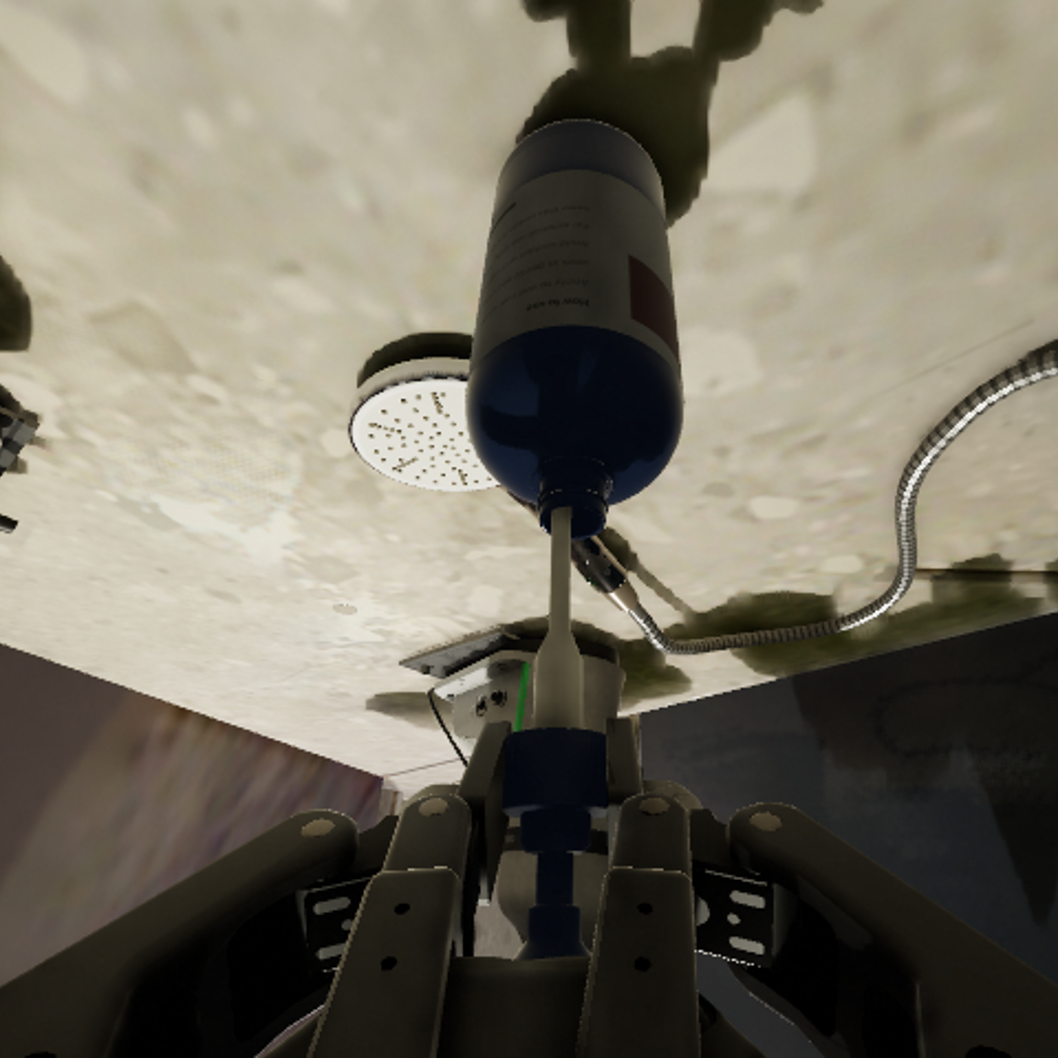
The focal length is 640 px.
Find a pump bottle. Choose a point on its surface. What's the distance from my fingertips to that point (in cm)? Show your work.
Where the fingertips would meet: at (559, 759), depth ≈ 15.8 cm
Pump bottle: at (598, 395), depth ≈ 17.8 cm
Forward = object depth - fingertip depth = 17.8 - 15.8 = 2.0 cm
Right of the fingertips ≈ 1.0 cm
Down from the fingertips ≈ -9.4 cm
Straight-line distance = √(forward² + right² + down²) = √(2.0² + 1.0² + (-9.4)²) = 9.7 cm
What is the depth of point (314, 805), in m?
1.133
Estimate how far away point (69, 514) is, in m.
0.487
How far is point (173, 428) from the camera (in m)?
0.402
